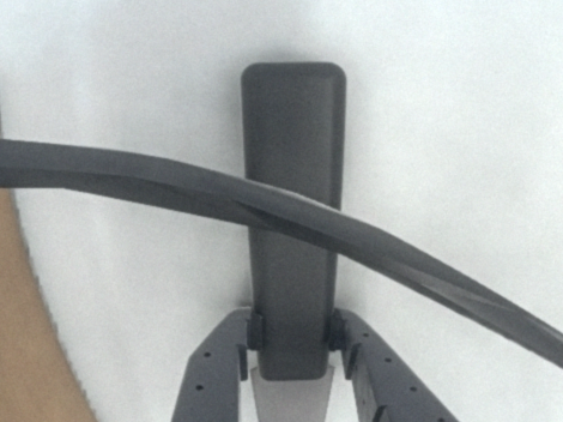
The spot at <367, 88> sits 8 cm from the camera.
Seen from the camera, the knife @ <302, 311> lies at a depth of 9 cm.
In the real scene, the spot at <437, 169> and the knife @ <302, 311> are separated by 5 cm, point to point.
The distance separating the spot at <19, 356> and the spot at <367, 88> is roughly 11 cm.
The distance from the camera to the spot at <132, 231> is 9 cm.
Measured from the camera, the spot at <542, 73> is 8 cm away.
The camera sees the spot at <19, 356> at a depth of 8 cm.
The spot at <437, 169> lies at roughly 9 cm from the camera.
